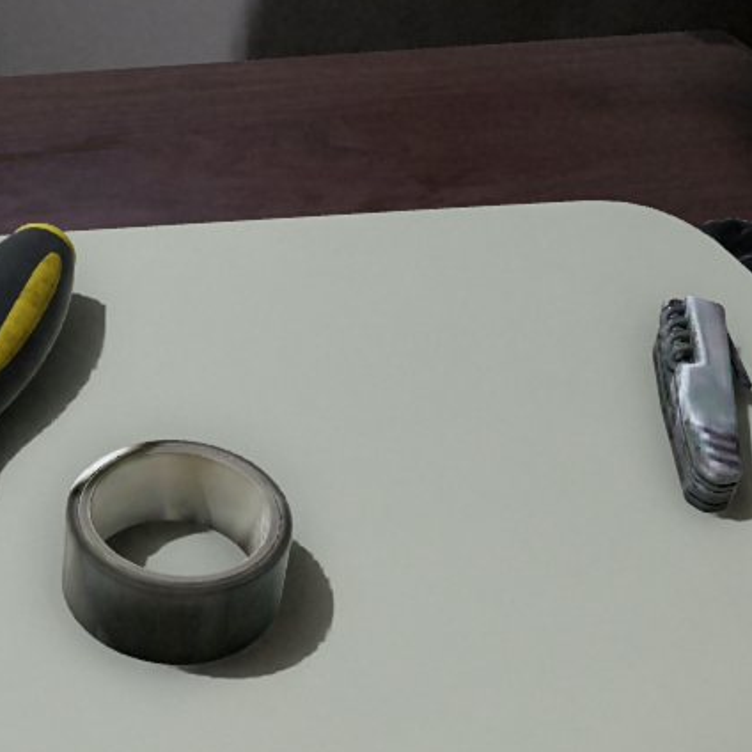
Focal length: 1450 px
the black tape roll width across (cm):
4
the black tape roll depth estimate (cm):
26
